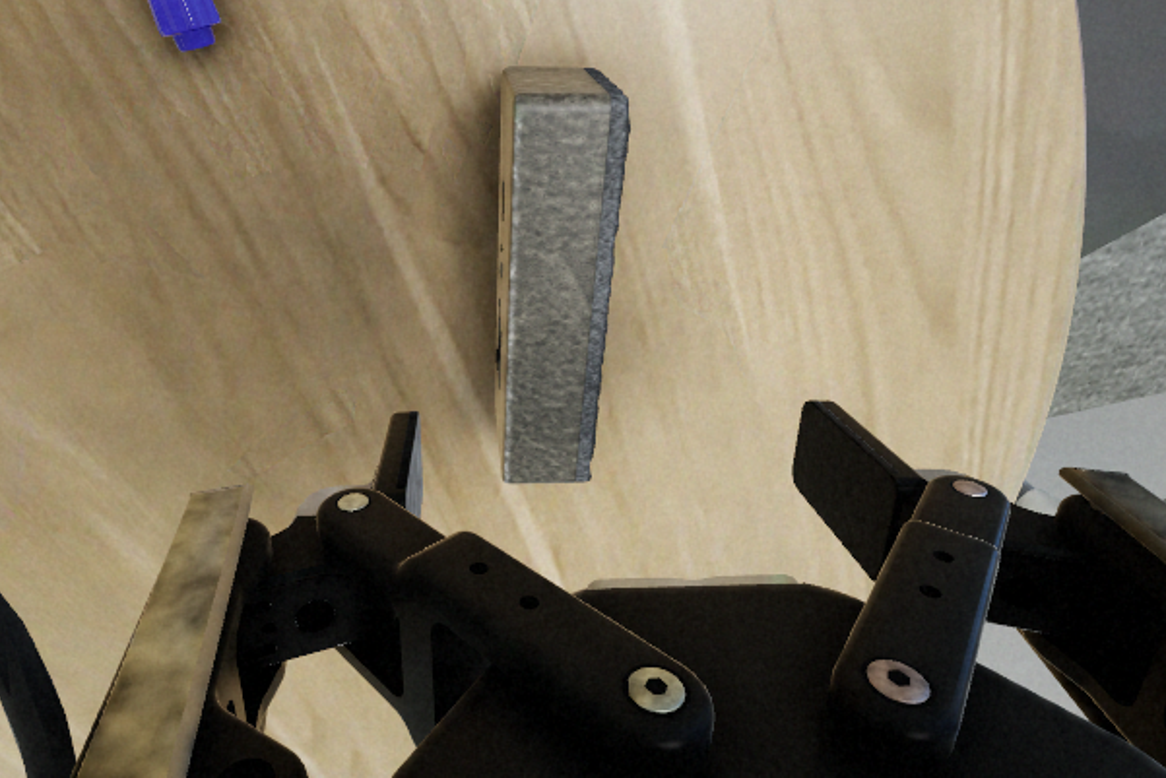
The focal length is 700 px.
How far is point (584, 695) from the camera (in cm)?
7.2
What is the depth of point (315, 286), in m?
0.25
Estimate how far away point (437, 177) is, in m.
0.23
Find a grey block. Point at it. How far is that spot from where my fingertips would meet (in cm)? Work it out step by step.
Where the fingertips would meet: pixel (601, 417), depth ≈ 17.3 cm
Grey block: pixel (550, 171), depth ≈ 18.2 cm
Forward = object depth - fingertip depth = 18.2 - 17.3 = 0.9 cm
Right of the fingertips ≈ -1.2 cm
Down from the fingertips ≈ -6.3 cm
Distance = √(forward² + right² + down²) = √(0.9² + (-1.2)² + (-6.3)²) = 6.5 cm
